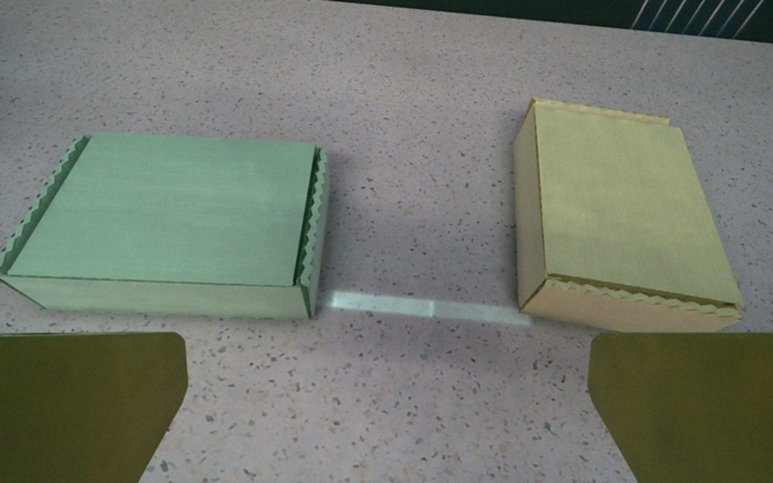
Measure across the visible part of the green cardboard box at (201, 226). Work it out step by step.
Actual size ≈ 15.7 cm
Opposite edges: (24, 218), (324, 232)
Size in pixels = √((324 − 24)² + (232 − 218)²) = 300 px
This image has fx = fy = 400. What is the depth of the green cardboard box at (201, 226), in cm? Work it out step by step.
Depth = focal length × actual size / size in pixels = 400 × 15.7 / 300 = 20.9 cm
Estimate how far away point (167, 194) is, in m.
0.228
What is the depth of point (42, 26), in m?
0.383
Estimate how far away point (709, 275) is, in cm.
21.8
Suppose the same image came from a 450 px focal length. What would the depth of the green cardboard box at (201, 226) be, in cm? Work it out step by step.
Depth = focal length × actual size / size in pixels = 450 × 15.7 / 300 = 23.6 cm
